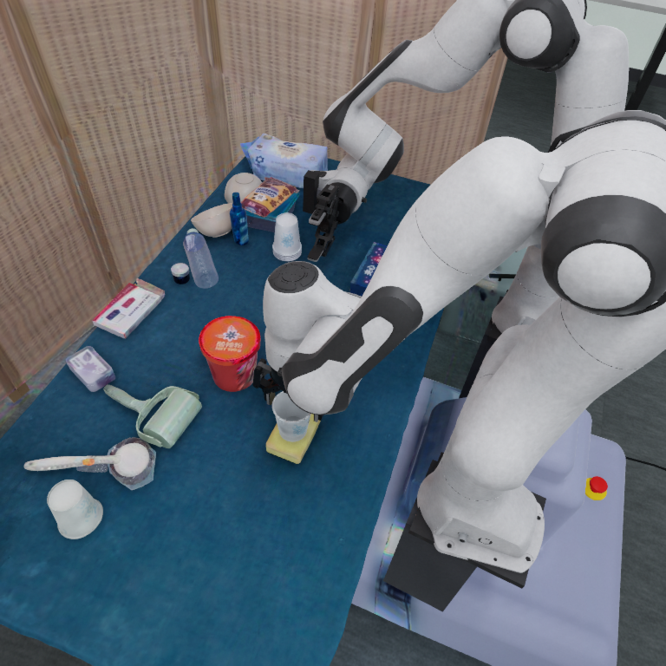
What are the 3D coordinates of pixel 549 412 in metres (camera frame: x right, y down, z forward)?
(0.247, 0.090, 0.636)

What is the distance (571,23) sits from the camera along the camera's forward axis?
2.736ft

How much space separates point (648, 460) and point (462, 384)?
2.234 feet

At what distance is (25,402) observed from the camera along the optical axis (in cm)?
196.8

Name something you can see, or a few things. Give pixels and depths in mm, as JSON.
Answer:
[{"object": "white brush", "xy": [129, 467], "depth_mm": 983}, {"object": "white paper cup", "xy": [83, 516], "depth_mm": 914}, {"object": "small purple box", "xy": [87, 363], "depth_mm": 1133}, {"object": "translucent plastic bottle", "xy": [205, 264], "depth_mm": 1301}, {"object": "green lint roller", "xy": [186, 405], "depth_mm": 1066}]

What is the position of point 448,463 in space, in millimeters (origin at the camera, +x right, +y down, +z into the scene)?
(179, 201, 861)

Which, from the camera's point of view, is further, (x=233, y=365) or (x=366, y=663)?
(x=366, y=663)

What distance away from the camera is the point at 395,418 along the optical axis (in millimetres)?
1125

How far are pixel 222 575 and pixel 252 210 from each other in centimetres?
87.1

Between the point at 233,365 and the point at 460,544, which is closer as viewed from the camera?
the point at 460,544

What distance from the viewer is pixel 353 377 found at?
2.203 feet

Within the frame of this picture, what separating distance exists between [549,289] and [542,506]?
0.432 m

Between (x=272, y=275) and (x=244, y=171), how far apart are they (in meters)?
0.986

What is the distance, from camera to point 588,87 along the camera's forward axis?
2.909 feet

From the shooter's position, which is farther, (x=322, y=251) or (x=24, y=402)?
(x=24, y=402)

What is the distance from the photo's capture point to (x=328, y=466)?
104.7cm

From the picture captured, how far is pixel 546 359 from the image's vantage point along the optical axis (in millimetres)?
608

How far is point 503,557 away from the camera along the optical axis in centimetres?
94.1
